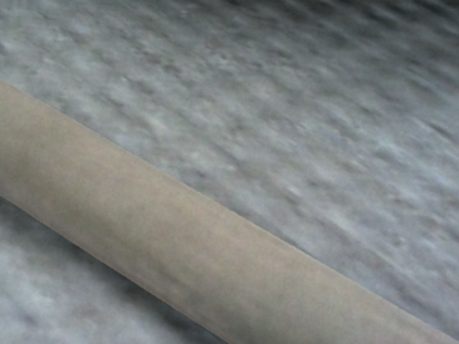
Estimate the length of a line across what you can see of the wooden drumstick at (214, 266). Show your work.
Actual size ≈ 1.5 cm
Endpoints: (186, 316), (242, 217)
Size in the image = √((242 − 186)² + (316 − 217)²) = 114 px
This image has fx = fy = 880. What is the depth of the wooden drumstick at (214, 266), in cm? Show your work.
Distance = focal length × actual size ÷ size in the image = 880 × 1.5 ÷ 114 = 11.6 cm
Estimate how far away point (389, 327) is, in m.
0.103
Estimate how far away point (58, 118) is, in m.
0.126
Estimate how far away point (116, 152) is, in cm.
12.2
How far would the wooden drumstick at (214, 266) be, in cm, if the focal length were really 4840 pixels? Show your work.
Distance = focal length × actual size ÷ size in the image = 4840 × 1.5 ÷ 114 = 63.7 cm
